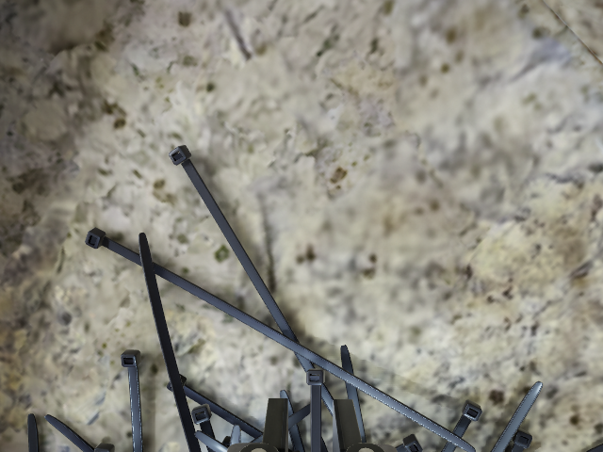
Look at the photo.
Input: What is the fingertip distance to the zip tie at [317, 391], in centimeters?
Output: 3.1
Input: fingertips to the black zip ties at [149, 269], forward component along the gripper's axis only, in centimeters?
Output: 3.8
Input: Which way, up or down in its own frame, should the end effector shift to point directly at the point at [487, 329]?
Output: up
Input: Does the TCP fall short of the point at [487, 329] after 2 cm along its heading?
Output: Yes
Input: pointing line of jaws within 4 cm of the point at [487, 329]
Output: No
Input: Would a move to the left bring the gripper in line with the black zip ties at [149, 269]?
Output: Yes
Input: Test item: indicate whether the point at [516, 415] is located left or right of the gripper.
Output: right
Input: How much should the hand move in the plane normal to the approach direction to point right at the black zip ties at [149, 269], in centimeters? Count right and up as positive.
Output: [-6.9, 5.1]
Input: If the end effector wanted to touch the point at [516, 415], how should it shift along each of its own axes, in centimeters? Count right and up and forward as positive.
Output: [9.1, -1.3, 3.5]
